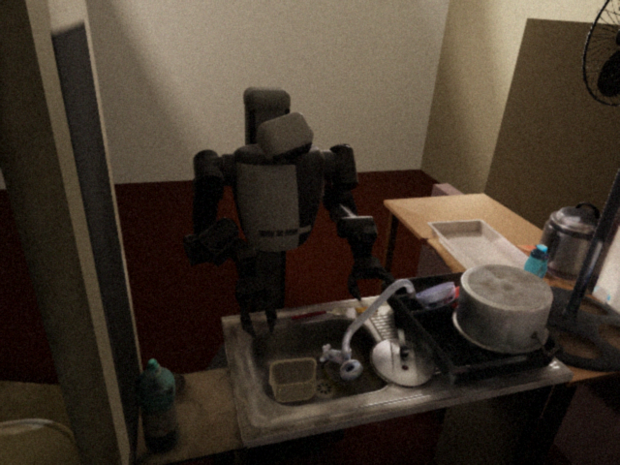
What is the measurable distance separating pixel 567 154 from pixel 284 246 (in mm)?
1521

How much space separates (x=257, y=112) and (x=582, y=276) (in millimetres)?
1243

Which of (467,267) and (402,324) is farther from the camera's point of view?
(467,267)

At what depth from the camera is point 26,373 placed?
2327 mm

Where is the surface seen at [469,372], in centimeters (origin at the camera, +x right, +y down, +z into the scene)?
(45.1, 39.6, 127.2)

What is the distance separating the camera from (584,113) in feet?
6.710

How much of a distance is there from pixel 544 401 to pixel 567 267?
693 mm

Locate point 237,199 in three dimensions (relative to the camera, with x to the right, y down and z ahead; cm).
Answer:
(-23.2, -10.7, 144.3)

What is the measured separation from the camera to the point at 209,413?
1185mm

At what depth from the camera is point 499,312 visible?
4.175 feet

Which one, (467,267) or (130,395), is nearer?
(130,395)

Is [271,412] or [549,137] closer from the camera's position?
[271,412]

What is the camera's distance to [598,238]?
146.1 cm

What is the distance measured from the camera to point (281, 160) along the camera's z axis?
132.0 cm

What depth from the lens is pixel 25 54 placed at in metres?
0.815

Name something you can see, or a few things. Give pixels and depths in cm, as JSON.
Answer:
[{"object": "turquoise dish soap bottle", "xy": [154, 410], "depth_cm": 99.8}, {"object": "pot lid", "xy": [405, 369], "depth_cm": 132.6}, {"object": "black round stand", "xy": [560, 316], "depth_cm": 163.3}, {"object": "translucent plastic container", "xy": [294, 372], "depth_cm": 134.6}, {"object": "large metal pot", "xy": [514, 315], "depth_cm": 126.1}]

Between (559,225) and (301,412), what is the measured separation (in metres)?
1.334

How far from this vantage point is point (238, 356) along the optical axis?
1.367 metres
